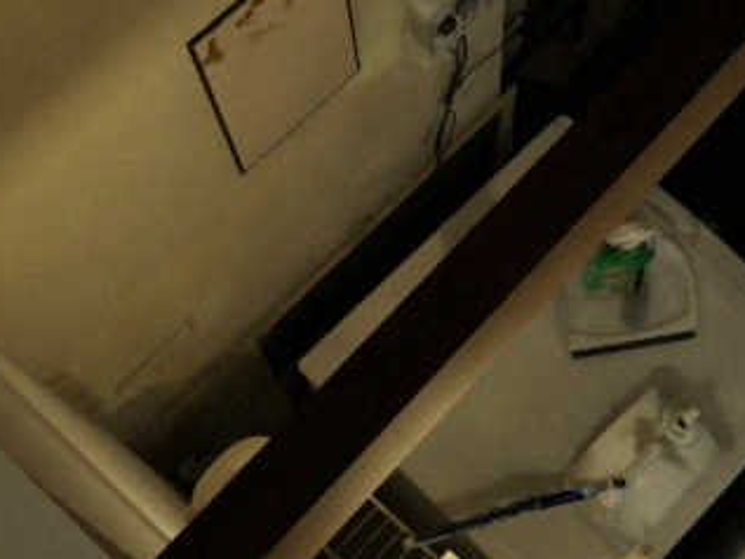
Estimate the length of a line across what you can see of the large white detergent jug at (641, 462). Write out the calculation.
Real size ≈ 15.7 cm
Edge pixels: (606, 427), (678, 500)
Size in the image = sqrt((678 - 606)^2 + (500 - 427)^2) = 103 px
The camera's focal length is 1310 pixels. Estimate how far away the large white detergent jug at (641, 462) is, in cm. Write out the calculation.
Depth = focal length * real size / size in the image = 1310 * 15.7 / 103 = 199.7 cm
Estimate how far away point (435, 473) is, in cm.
223.4
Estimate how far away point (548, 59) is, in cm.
364.5
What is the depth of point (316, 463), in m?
0.75
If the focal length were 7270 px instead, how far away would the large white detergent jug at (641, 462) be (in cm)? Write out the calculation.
Depth = focal length * real size / size in the image = 7270 * 15.7 / 103 = 1108.1 cm
